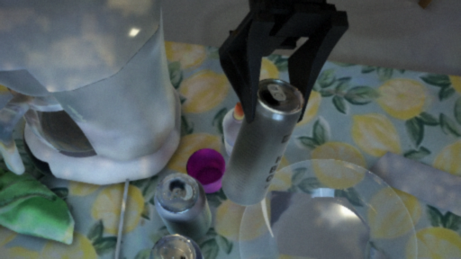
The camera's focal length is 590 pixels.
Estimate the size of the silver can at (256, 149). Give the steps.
True span ≈ 15.7 cm
Endpoints: (234, 203), (286, 81)
Apparent span = sqrt((286 - 234)^2 + (203 - 81)^2) = 133 px
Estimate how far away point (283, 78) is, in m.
0.93
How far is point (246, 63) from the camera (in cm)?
62.0
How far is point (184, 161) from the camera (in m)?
0.88
